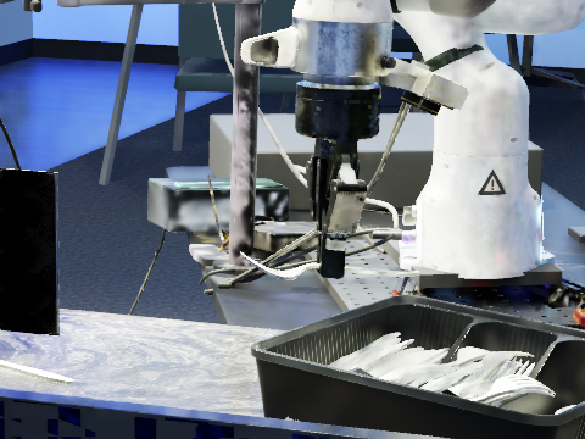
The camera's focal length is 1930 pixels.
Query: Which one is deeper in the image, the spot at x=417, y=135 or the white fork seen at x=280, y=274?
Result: spot at x=417, y=135
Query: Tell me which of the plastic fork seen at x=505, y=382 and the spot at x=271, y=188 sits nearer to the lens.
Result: plastic fork seen at x=505, y=382
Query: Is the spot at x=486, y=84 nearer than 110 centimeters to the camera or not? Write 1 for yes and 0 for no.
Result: 0
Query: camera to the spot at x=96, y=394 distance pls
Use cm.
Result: 173
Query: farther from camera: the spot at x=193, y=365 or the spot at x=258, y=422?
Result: spot at x=193, y=365
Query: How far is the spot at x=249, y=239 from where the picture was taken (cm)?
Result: 245
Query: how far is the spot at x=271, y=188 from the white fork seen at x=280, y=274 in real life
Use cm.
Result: 99
